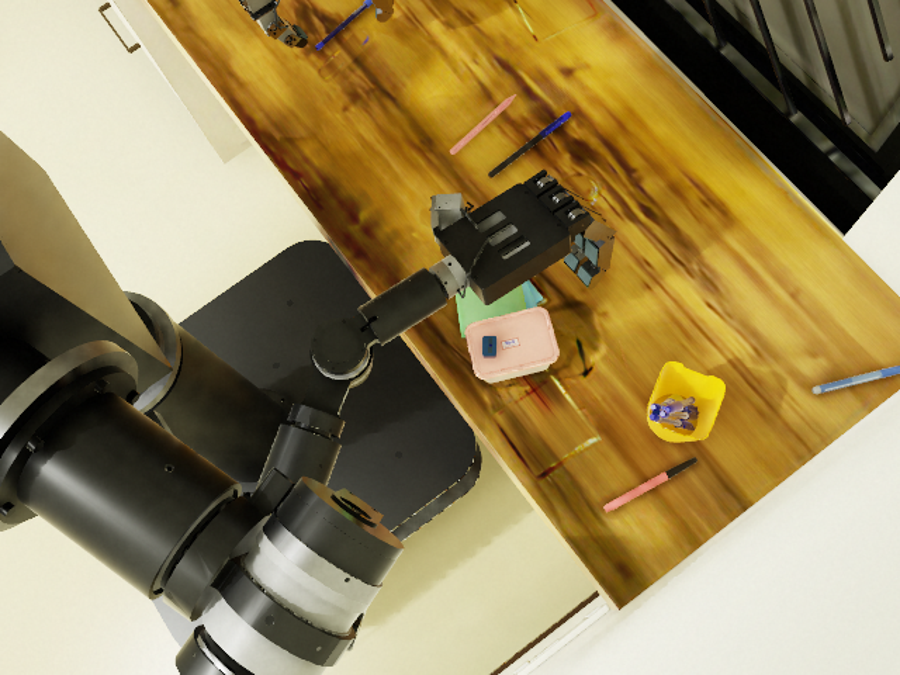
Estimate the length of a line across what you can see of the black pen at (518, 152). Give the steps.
True size ≈ 15.4 cm
Opposite edges: (488, 176), (570, 113)
Size in pixels = sqrt((570 - 488)^2 + (176 - 113)^2) = 103 px
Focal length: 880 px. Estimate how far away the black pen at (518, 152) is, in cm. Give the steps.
Distance from the camera = focal length * true size / size in pixels = 880 * 15.4 / 103 = 131.6 cm
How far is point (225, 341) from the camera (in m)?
1.659
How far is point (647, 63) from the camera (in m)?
1.294
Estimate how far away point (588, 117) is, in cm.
127.7
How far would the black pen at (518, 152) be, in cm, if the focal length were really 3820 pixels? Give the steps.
Distance from the camera = focal length * true size / size in pixels = 3820 * 15.4 / 103 = 571.1 cm
